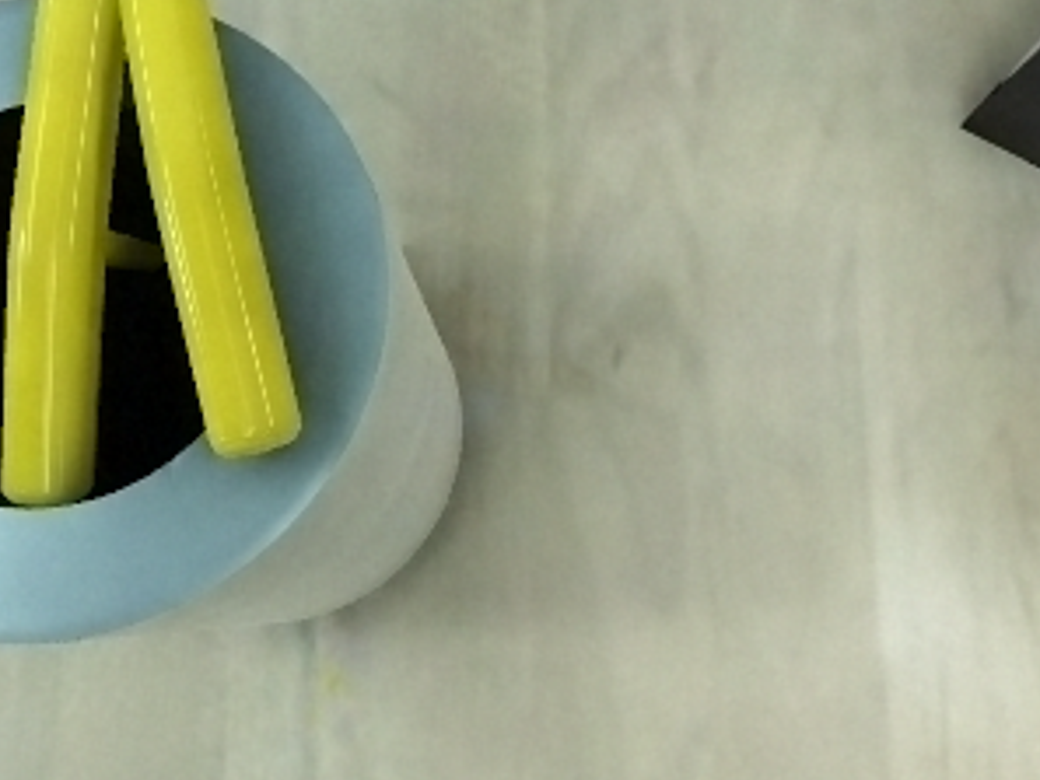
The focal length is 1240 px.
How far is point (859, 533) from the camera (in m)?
0.333
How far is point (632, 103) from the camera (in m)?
0.362
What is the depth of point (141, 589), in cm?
17.6
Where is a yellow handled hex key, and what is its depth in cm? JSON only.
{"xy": [204, 264], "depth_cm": 17.1}
